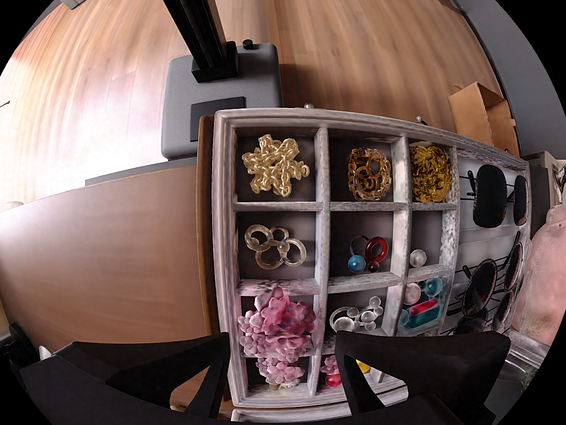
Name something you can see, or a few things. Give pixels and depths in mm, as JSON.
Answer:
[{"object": "black square sunglasses", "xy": [485, 198], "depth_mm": 110}, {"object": "gold chain jewelry", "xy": [275, 176], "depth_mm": 113}, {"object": "black round sunglasses", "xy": [473, 322], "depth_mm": 115}, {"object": "pink flower ornament", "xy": [266, 332], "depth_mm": 100}]

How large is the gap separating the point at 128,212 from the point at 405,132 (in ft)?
0.775

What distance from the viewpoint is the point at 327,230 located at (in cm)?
10.9

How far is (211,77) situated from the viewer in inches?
24.70

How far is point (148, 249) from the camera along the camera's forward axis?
0.167m

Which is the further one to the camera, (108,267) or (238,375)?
(108,267)

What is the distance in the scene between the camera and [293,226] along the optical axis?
124 mm

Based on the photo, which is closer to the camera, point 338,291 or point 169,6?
point 338,291

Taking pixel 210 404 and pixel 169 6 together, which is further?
pixel 169 6

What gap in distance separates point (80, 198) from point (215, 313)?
0.667 ft

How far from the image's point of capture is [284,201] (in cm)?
12.3

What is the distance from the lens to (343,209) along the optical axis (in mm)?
109

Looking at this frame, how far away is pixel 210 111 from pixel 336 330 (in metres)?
0.740

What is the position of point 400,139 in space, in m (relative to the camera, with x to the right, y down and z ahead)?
(0.074, -0.045, 0.113)

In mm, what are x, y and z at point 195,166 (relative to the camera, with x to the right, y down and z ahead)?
(-75, -39, 168)

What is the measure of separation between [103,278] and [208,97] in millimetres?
697

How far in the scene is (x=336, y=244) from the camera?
0.411 feet

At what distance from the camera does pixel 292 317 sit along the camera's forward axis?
10.5cm
